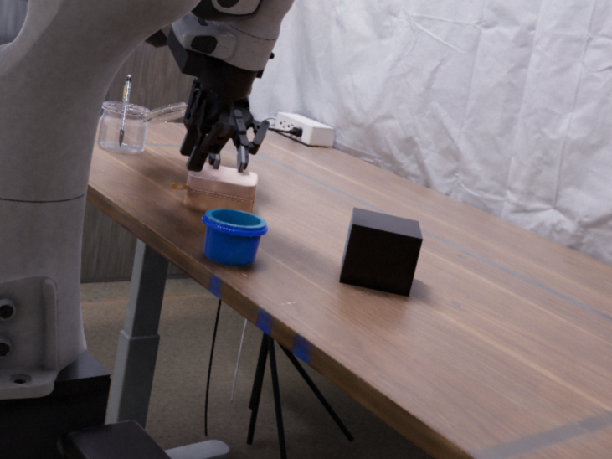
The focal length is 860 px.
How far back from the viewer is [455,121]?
5.462 feet

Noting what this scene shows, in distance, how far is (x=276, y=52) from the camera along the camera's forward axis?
2085 millimetres

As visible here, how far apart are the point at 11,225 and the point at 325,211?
78.7 cm

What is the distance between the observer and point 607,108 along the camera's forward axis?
1.411 metres

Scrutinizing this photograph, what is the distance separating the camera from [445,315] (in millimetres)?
1016

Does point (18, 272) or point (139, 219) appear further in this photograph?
point (139, 219)

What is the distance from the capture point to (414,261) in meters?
1.041

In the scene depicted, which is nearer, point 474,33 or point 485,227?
point 485,227

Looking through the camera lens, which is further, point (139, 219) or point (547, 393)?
point (139, 219)

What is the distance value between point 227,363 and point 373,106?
50.21 inches

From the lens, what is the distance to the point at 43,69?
1.985 ft

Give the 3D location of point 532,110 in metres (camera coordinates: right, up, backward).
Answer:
(0.405, 0.212, -1.530)

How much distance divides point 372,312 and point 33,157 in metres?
0.465

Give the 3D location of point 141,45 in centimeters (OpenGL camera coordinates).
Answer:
(-58.5, 65.3, -307.5)

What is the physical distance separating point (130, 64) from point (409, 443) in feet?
5.330

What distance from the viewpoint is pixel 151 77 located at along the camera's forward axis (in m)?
3.139

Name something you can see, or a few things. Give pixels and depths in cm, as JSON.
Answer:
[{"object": "black box", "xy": [369, 250], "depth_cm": 104.1}, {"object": "clear container", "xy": [128, 125], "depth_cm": 147.5}, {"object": "white power strip box", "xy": [284, 123], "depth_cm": 198.3}, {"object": "blue bowl", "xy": [231, 233], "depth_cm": 101.2}]

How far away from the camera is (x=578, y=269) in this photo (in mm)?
1348
